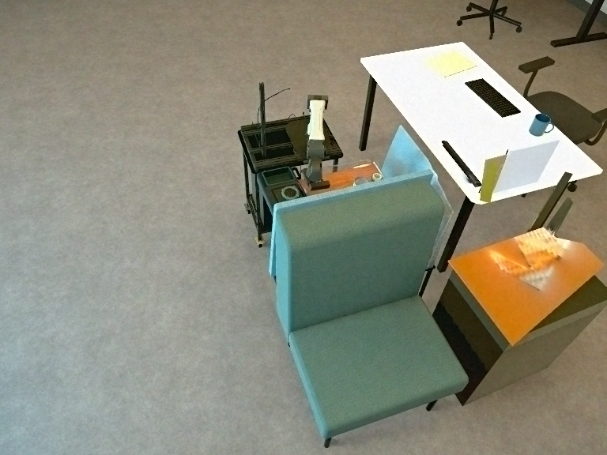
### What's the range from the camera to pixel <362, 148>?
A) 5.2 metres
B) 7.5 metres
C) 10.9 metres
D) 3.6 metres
D)

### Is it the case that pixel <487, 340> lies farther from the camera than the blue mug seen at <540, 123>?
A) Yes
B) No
B)

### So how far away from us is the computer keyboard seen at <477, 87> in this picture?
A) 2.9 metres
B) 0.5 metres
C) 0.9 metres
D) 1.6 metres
A)

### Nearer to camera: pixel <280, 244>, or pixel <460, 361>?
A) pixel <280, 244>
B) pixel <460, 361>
A)

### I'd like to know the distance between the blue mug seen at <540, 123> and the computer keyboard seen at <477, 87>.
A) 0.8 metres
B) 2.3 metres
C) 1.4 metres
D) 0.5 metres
D)

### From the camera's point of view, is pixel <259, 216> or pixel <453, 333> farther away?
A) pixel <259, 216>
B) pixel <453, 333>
A)

